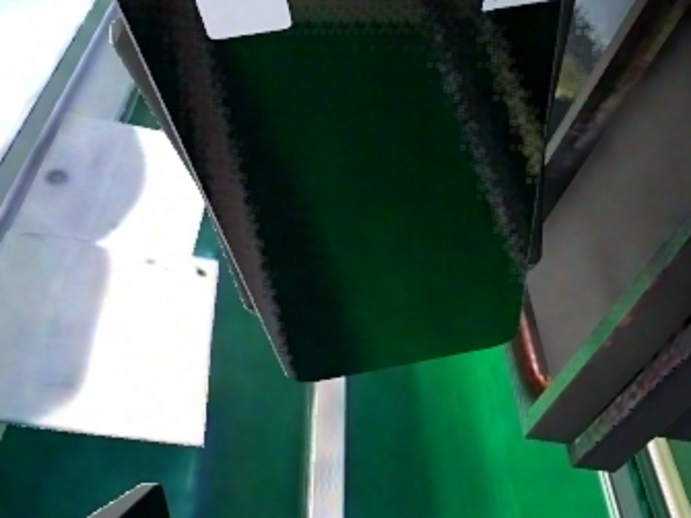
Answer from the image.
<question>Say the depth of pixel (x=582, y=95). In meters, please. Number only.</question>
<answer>0.314</answer>
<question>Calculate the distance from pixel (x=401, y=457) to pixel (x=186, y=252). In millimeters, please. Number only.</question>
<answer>240</answer>
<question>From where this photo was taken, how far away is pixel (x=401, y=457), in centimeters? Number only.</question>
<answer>60.3</answer>
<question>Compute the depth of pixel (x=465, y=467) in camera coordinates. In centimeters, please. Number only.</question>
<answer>61.0</answer>
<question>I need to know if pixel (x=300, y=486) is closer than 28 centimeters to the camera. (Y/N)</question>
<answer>N</answer>
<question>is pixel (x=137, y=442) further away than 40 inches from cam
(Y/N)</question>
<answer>N</answer>
